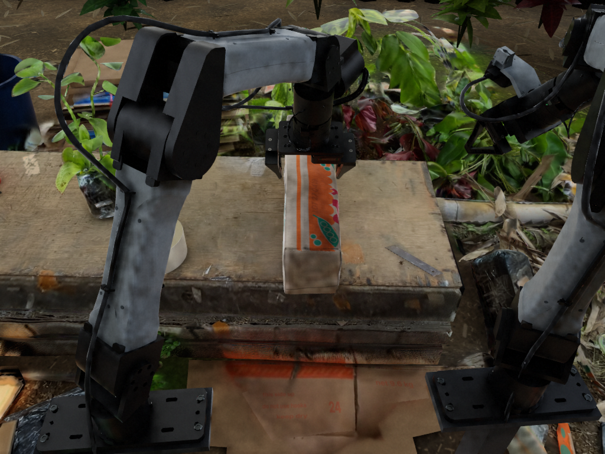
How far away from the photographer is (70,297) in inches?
32.82

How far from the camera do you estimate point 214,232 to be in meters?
0.887

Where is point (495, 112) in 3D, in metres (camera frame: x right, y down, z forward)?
(0.279, -0.165, 0.699)

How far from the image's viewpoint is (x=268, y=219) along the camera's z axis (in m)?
0.917

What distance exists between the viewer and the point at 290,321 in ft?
2.765

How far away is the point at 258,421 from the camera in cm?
89.0

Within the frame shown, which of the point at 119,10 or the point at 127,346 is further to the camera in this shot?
the point at 119,10

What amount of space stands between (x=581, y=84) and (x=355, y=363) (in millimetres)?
580

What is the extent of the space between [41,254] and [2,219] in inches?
5.66

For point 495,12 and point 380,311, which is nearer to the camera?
point 380,311

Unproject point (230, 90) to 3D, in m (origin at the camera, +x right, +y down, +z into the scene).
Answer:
(-0.073, -0.138, 0.489)

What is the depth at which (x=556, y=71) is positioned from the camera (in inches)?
71.84

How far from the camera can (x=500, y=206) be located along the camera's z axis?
4.145 ft

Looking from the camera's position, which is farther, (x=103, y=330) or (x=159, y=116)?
(x=103, y=330)

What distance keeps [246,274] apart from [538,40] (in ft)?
6.454

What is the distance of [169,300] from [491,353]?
637mm

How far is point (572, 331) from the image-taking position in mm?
531
